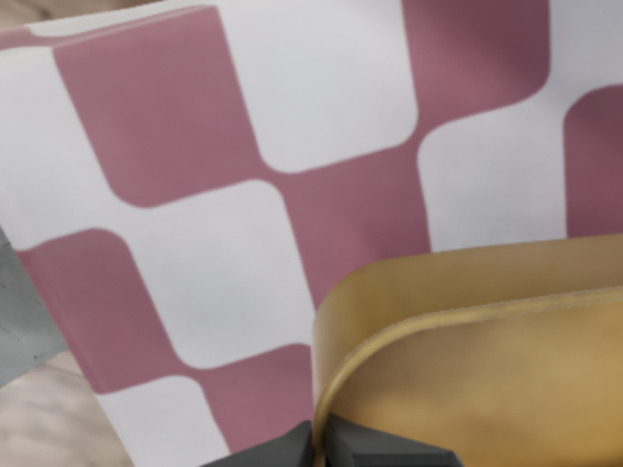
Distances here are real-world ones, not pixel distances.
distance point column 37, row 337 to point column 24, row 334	2.0 centimetres
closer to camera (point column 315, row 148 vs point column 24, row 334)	point column 315, row 148
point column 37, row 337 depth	77.1 centimetres
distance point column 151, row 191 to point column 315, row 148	7.5 centimetres
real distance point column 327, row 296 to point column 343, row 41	11.1 centimetres
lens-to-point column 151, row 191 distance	20.4 centimetres
